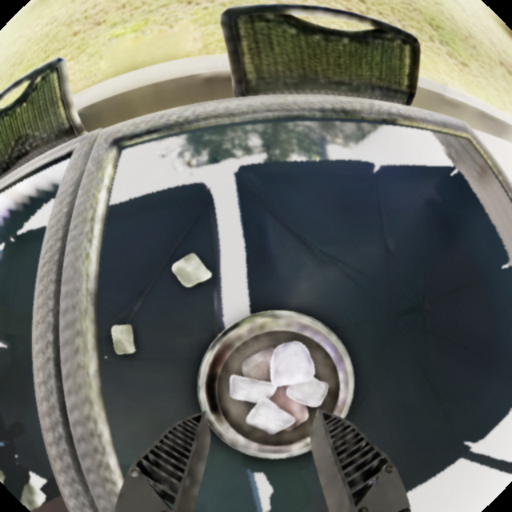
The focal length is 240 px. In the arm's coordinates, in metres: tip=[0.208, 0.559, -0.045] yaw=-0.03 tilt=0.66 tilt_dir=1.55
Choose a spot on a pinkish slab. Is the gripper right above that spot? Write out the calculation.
Pinkish slab: pixel (261, 362)
Going straight down, the gripper lands at: (259, 402)
Offset right in the picture ~ 0.001 m
Offset up in the picture ~ 0.031 m
Picture right, in the arm's axes = (cos(yaw), sin(yaw)) = (cos(-0.03), sin(-0.03)) = (1.000, -0.030)
Picture up, in the arm's axes = (-sin(yaw), cos(yaw)) = (0.030, 1.000)
Move = offset right * picture right + offset up * picture up = 0.001 * (1.000, -0.030) + 0.031 * (0.030, 1.000) = (0.002, 0.031) m
New position = tip + move = (0.208, 0.559) + (0.002, 0.031) = (0.210, 0.590) m
Length of the move = sqrt(0.002**2 + 0.031**2) = 0.031 m
Lined up (within 0.02 m)? 0.031 >= 0.02, so no
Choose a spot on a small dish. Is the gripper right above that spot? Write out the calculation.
Small dish: pixel (310, 335)
Going straight down, the gripper lands at: (259, 402)
Offset right in the picture ~ 0.037 m
Offset up in the picture ~ 0.049 m
Picture right, in the arm's axes = (cos(yaw), sin(yaw)) = (cos(-0.03), sin(-0.03)) = (1.000, -0.030)
Picture up, in the arm's axes = (-sin(yaw), cos(yaw)) = (0.030, 1.000)
Move = offset right * picture right + offset up * picture up = 0.037 * (1.000, -0.030) + 0.049 * (0.030, 1.000) = (0.038, 0.048) m
New position = tip + move = (0.208, 0.559) + (0.038, 0.048) = (0.246, 0.607) m
Length of the move = sqrt(0.038**2 + 0.048**2) = 0.061 m
Lined up (within 0.02 m)? 0.061 >= 0.02, so no
